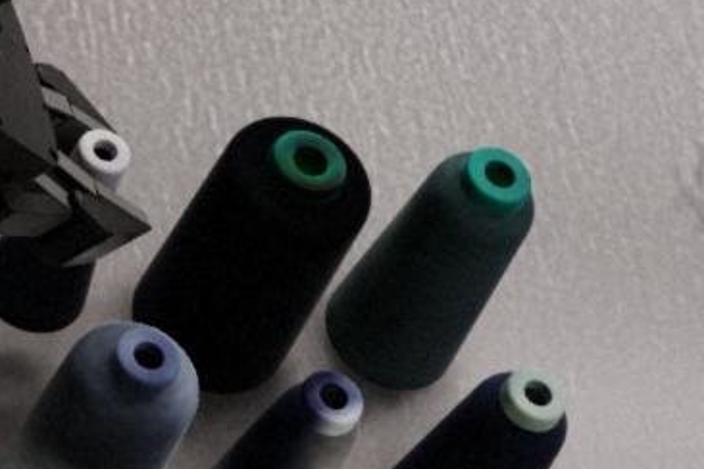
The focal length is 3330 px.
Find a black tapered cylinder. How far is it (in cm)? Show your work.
Location: (291, 227)
Endpoints: (186, 209), (321, 296)
Size in pixels = √((321 − 186)² + (296 − 209)²) = 161 px
Real size ≈ 6.0 cm
Distance = focal length × real size / size in pixels = 3330 × 6.0 / 161 = 124.1 cm
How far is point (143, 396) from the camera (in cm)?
114.1
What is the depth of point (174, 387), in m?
1.148
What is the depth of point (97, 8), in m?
1.384
